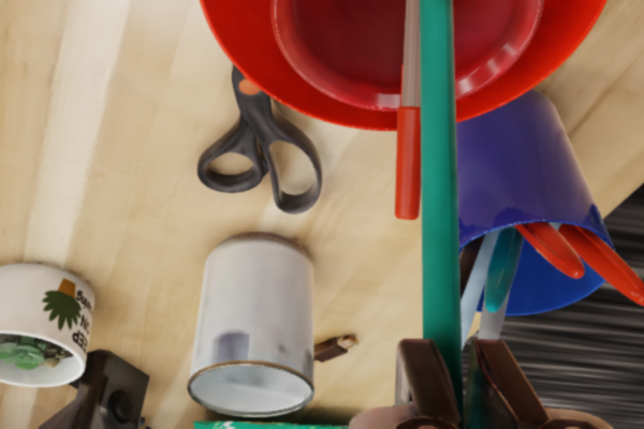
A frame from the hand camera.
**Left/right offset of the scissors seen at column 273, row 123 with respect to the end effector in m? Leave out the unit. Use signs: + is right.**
-0.048

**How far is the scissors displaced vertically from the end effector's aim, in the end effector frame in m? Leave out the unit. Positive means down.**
-0.029

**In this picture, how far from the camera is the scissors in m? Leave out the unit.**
0.394

